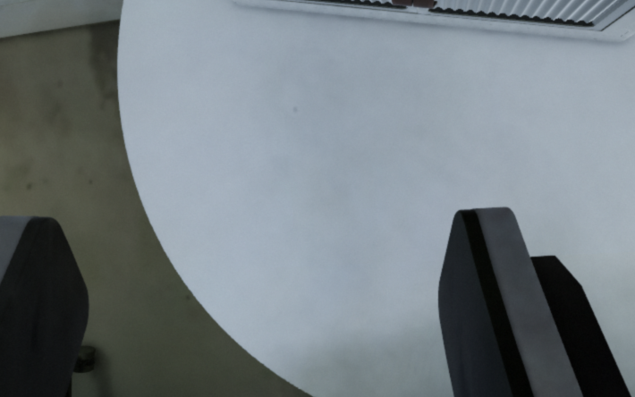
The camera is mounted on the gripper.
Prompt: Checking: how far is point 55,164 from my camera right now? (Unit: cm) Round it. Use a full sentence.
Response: The image puts point 55,164 at a depth of 164 cm.

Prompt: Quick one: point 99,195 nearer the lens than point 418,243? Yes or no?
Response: no

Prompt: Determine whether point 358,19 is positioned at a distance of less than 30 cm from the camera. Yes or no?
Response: no

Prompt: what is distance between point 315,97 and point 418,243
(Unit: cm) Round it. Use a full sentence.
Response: The segment joining point 315,97 and point 418,243 has a length of 22 cm.

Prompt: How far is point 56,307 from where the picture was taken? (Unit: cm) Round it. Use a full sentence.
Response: The distance from the camera to point 56,307 is 8 cm.

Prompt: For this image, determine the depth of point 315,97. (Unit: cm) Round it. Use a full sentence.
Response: Point 315,97 lies at roughly 76 cm from the camera.

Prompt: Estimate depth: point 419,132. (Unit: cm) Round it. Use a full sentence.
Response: Seen from the camera, point 419,132 lies at a depth of 74 cm.

